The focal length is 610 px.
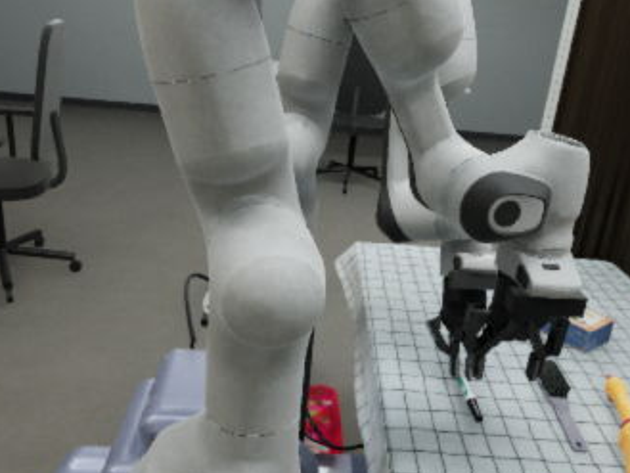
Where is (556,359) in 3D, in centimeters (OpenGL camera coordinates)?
(45.6, -23.1, -114.0)

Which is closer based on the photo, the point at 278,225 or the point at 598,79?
the point at 278,225

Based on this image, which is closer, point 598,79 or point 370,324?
point 370,324

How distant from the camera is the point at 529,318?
801mm

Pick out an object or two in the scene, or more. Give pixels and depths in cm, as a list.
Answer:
- grey brush (550,376): 102.6 cm

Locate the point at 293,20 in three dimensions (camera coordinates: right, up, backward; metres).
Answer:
(-0.034, 0.352, -1.004)

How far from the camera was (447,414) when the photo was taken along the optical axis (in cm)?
96.0

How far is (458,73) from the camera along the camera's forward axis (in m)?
0.903

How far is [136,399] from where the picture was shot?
1.019m

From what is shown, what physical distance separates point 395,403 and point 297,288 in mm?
521

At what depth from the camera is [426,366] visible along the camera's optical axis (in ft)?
3.550

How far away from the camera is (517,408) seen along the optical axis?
3.233ft

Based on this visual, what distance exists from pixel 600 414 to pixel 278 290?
2.370 ft

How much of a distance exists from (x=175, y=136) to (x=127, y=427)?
57.3cm

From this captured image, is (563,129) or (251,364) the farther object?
(563,129)

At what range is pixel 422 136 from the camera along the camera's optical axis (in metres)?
0.752

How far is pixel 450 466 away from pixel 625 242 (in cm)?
107.2

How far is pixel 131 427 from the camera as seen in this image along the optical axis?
950 millimetres
